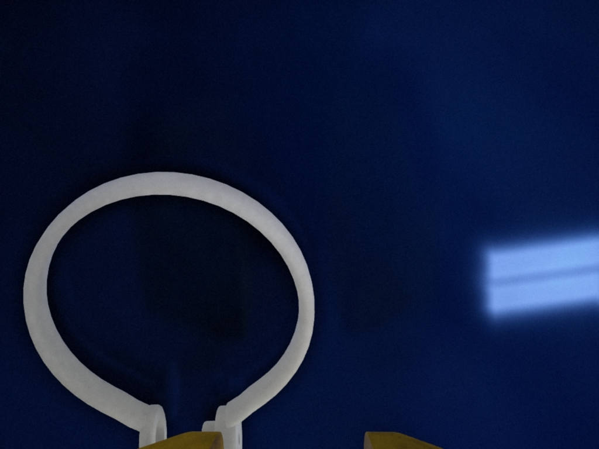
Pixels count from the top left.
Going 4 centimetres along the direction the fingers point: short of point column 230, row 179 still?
no

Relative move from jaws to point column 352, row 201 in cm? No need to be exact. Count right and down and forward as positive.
(1, -4, 2)

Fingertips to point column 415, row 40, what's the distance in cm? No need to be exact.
6

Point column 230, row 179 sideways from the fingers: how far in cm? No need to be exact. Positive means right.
-1

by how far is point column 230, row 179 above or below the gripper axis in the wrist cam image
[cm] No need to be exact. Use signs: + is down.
-4

